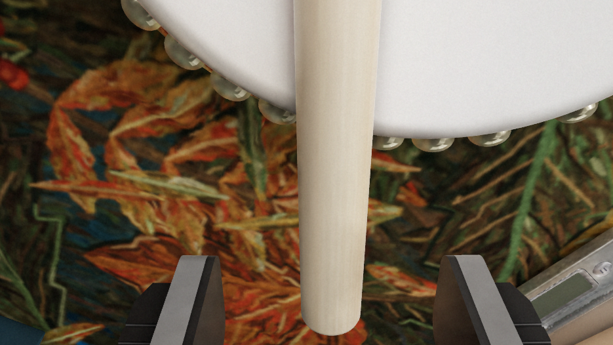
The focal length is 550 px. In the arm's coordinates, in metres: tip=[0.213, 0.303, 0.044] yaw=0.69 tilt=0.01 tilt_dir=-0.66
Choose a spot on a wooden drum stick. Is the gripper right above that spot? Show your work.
Wooden drum stick: at (338, 212)
Spot straight below the gripper: (328, 256)
Offset right in the picture ≈ 0.002 m
Offset up in the picture ≈ 0.012 m
Picture right, in the arm's axes = (cos(yaw), sin(yaw)) = (cos(0.69), sin(0.69)) = (0.771, 0.637)
Picture up, in the arm's axes = (-sin(yaw), cos(yaw)) = (-0.637, 0.771)
Move = offset right × picture right + offset up × picture up = 0.002 × (0.771, 0.637) + 0.012 × (-0.637, 0.771) = (-0.006, 0.011) m
New position = tip + move = (0.213, 0.303) + (-0.006, 0.011) = (0.207, 0.314) m
Length of the move = √((-0.006)² + 0.011²) = 0.013 m
Lined up (within 0.02 m)? 0.013 < 0.02, so yes
